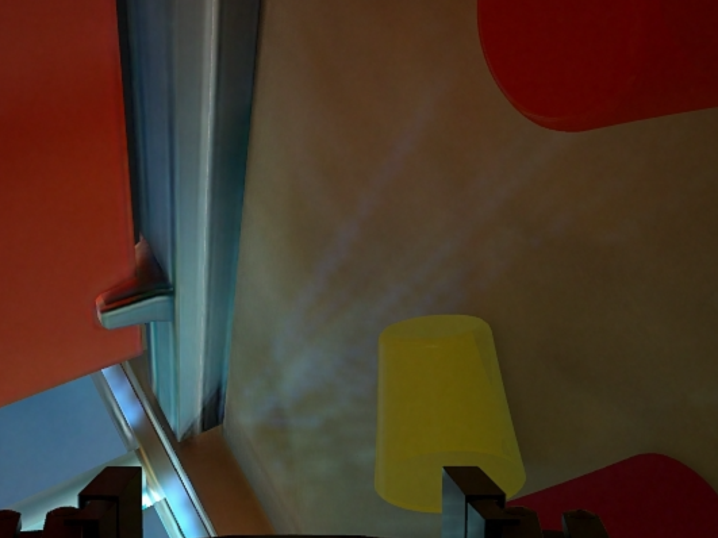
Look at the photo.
If the hand keeps moving straight where it points, how far until the fingertips are level with the yellow cup at pixel (438, 425)?
(A) 40.4 centimetres (B) 21.3 centimetres
(B) 21.3 centimetres

Which way is the yellow cup at pixel (438, 425) from the fingertips, left or right, and how far?
(A) 6.7 centimetres to the left (B) 6.7 centimetres to the right
(B) 6.7 centimetres to the right

